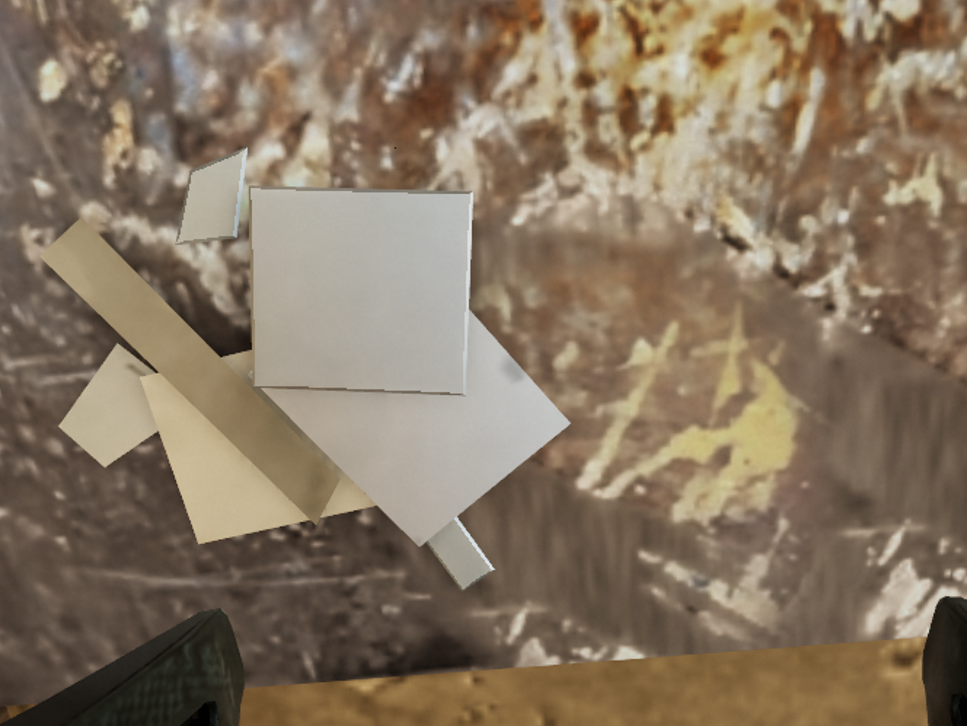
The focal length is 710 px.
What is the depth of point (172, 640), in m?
0.09
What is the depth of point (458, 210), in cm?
25.3
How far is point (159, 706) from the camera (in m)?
0.08
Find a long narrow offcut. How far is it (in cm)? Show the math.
Position in the image: (239, 424)
Endpoints: (60, 236), (327, 503)
Span in the image = √((327 - 60)² + (503 - 236)²) = 378 px
Actual span ≈ 13.6 cm
Depth = focal length · actual span / span in the image = 710 · 13.6 / 378 = 25.5 cm
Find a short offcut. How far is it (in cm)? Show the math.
Position in the image: (211, 194)
Endpoints: (205, 241), (216, 158)
Span in the image = √((216 - 205)² + (241 - 158)²) = 84 px
Actual span ≈ 3.0 cm
Depth = focal length · actual span / span in the image = 710 · 3.0 / 84 = 25.4 cm
